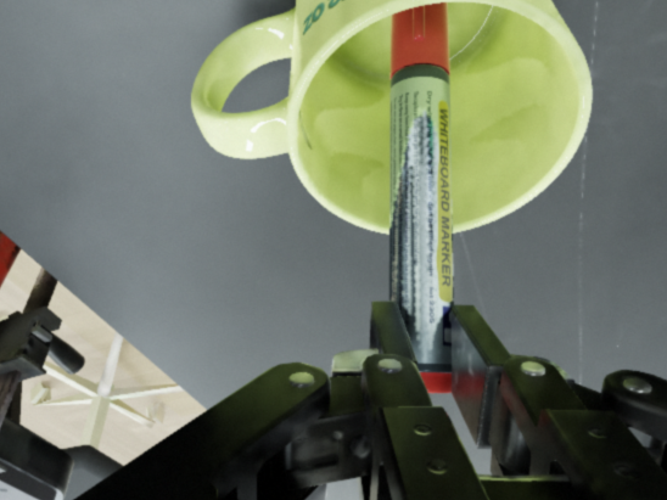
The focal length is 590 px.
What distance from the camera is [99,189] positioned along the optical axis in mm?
311

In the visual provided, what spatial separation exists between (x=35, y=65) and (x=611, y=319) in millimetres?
377

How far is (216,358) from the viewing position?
44.0 centimetres

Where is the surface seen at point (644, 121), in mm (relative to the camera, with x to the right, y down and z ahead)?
(147, -61, 286)

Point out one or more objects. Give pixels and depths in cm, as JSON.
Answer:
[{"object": "marker", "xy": [416, 84], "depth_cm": 17.1}, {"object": "yellow green cup", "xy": [513, 111], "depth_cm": 21.1}]

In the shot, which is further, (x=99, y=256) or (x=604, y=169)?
(x=99, y=256)

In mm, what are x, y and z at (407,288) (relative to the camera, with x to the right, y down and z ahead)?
(20, 10, 160)

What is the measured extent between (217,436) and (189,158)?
22.2 centimetres

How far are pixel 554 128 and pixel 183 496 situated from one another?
15.4cm

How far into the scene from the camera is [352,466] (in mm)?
118

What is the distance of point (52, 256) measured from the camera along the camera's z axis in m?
0.35

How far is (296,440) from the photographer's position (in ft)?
0.37

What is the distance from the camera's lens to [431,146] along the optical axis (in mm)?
167

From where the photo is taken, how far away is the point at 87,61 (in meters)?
0.26

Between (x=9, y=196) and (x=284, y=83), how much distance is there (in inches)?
6.60

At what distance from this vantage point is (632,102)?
0.912ft
